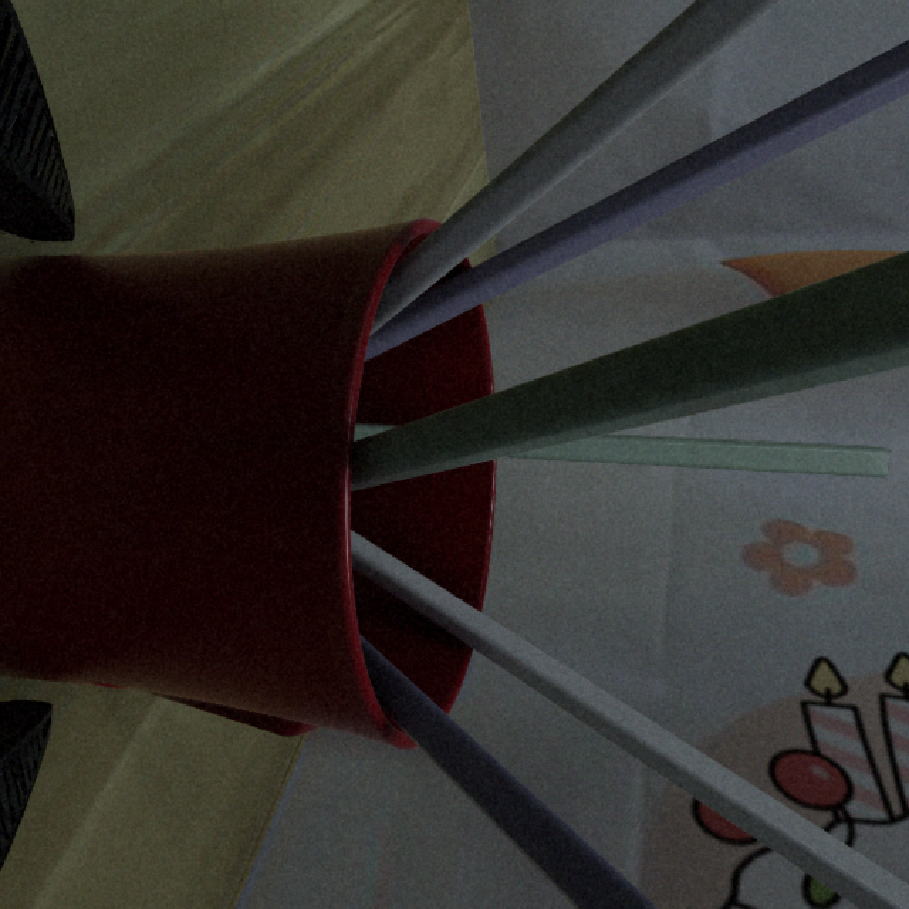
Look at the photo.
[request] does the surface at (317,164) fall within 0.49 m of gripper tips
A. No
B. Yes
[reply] B
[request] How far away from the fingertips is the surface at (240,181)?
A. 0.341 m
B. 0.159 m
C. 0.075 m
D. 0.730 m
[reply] B
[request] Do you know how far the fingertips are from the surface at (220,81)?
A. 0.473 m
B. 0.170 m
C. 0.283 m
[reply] B
